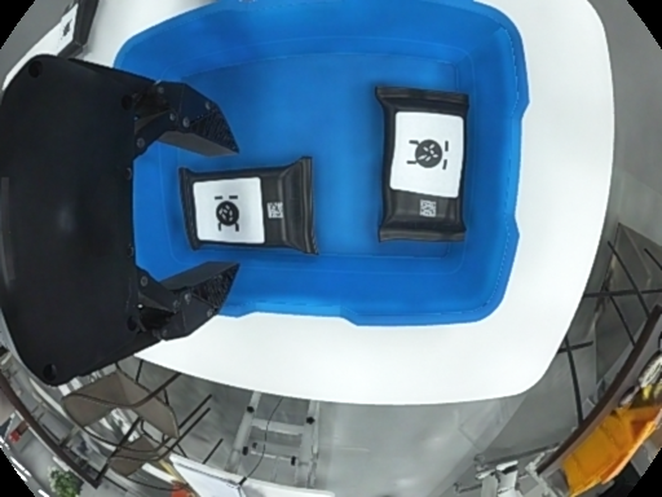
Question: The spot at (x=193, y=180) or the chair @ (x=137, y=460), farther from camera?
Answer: the chair @ (x=137, y=460)

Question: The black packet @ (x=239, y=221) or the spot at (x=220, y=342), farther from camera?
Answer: the spot at (x=220, y=342)

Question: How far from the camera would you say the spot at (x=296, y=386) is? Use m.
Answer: about 0.317 meters

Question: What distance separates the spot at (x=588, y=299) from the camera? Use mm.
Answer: about 1019 millimeters

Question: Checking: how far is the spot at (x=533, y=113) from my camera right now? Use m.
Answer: about 0.188 meters

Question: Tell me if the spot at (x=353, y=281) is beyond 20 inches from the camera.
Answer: no

